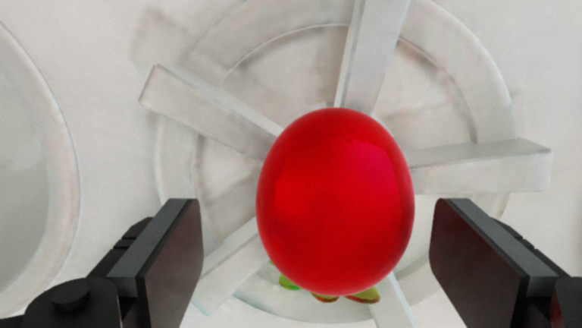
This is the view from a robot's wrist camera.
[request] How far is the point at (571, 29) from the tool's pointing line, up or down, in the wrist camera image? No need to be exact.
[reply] Up: 5 cm.
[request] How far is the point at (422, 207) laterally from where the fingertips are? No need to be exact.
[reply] Right: 4 cm.
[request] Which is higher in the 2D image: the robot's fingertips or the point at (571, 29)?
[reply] The point at (571, 29).
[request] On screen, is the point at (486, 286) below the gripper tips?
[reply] Yes.
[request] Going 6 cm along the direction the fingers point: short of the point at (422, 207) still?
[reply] No.
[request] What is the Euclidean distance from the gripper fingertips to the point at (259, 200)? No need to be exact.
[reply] 2 cm.
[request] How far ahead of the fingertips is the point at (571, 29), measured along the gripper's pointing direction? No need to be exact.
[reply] 4 cm.
